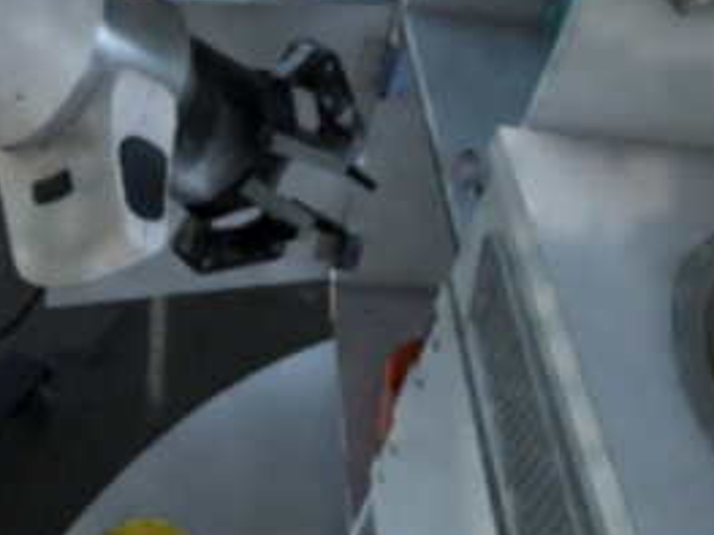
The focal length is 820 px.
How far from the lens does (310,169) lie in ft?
2.170

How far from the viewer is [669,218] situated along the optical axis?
0.306 m

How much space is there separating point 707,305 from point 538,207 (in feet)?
0.249

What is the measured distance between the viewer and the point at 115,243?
29.6 centimetres

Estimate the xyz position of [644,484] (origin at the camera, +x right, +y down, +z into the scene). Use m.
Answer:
(0.077, 0.058, 0.224)

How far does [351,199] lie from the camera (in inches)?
27.33

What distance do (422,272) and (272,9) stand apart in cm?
31.0

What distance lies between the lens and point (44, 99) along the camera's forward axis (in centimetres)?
28.5

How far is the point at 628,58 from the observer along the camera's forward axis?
30.5cm

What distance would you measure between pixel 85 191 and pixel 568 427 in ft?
0.618

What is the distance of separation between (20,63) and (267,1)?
0.939 feet

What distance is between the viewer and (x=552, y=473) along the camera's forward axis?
0.265 meters

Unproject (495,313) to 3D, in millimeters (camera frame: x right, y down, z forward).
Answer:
(55, 18, 323)

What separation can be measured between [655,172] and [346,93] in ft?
0.556

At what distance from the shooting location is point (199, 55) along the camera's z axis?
0.345m

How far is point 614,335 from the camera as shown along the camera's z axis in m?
0.259

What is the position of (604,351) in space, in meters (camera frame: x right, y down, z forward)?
(0.076, 0.025, 0.253)
